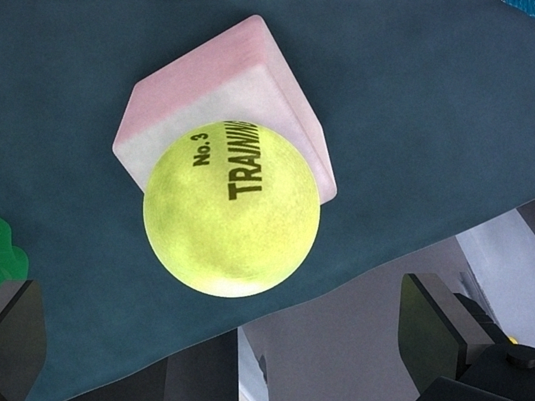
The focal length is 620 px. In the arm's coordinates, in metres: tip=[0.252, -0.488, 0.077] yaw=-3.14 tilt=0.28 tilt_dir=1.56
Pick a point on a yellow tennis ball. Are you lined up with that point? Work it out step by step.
Yellow tennis ball: pixel (248, 176)
Where the gripper would land: (224, 183)
Gap right in the image ≈ 0.008 m
Gap up in the image ≈ 0.001 m
Image right, in the arm's axes = (cos(yaw), sin(yaw)) = (cos(-3.14), sin(-3.14)) = (-1.000, -0.002)
Image up, in the arm's axes = (-sin(yaw), cos(yaw)) = (0.002, -1.000)
Move = gap right × image right + gap up × image up = 0.008 × (-1.000, -0.002) + 0.001 × (0.002, -1.000) = (-0.008, -0.001) m
New position = tip + move = (0.252, -0.488) + (-0.008, -0.001) = (0.244, -0.489) m
Distance to move = √((-0.008)² + (-0.001)²) = 0.008 m
Lined up (within 0.02 m)? 0.008 < 0.02, so yes
